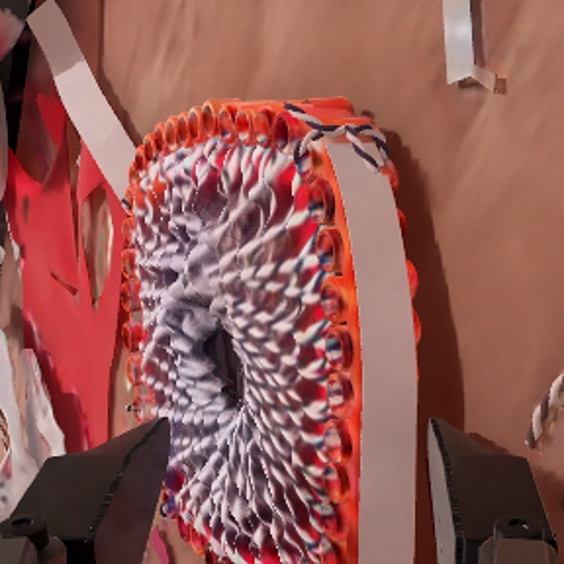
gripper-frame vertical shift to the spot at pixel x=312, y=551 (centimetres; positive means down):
2.9
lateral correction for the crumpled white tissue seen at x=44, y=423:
left
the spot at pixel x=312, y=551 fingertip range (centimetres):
3.0
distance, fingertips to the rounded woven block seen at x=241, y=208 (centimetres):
5.0
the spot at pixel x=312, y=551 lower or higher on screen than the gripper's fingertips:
lower
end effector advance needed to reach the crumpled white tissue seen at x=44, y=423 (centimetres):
20.9
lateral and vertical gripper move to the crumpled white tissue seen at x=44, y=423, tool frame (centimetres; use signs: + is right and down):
[-11.0, 8.5]
